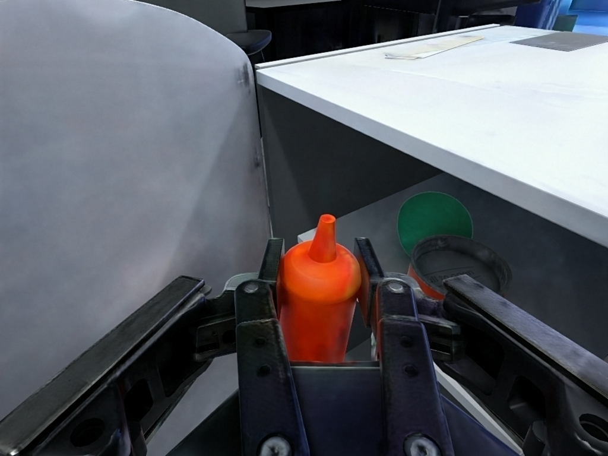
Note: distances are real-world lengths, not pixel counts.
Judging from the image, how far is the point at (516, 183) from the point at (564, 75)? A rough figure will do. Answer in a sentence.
The distance of the point at (516, 183) from the point at (564, 75) is about 6 inches.

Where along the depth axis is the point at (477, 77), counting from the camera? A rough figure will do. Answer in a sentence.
The estimated depth of the point at (477, 77) from the camera is 8 inches.

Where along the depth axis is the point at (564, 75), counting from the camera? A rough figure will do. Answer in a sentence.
Seen from the camera, the point at (564, 75) lies at a depth of 8 inches.

